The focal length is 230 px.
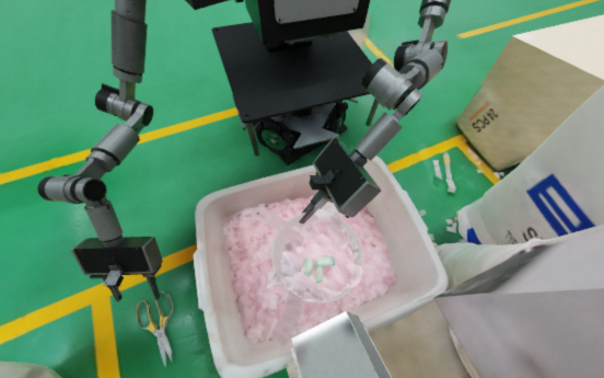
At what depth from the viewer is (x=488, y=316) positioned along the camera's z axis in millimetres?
251

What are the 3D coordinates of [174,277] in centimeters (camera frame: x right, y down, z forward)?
(-42.5, 29.9, 78.2)

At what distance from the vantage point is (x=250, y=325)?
0.569 m

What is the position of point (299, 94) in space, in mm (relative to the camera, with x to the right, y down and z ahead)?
(-6, -298, 735)

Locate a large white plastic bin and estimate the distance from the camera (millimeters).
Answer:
(211, 219), 598 millimeters

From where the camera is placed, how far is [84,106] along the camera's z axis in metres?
1.148

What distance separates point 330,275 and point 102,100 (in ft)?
2.384

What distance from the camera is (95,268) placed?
0.559m

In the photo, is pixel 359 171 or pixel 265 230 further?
pixel 265 230

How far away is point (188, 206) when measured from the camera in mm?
907

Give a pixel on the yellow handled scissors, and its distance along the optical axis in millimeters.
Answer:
[163,320], 712 millimeters

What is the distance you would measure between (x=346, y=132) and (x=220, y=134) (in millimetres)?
591

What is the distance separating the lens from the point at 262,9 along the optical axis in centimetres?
52.6

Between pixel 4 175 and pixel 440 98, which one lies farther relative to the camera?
pixel 440 98

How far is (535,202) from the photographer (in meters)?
0.509

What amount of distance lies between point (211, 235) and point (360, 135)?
0.814 metres

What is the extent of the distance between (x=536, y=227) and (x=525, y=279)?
1.422 ft

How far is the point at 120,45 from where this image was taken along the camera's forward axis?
560 millimetres

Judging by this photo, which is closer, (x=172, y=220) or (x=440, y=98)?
(x=172, y=220)
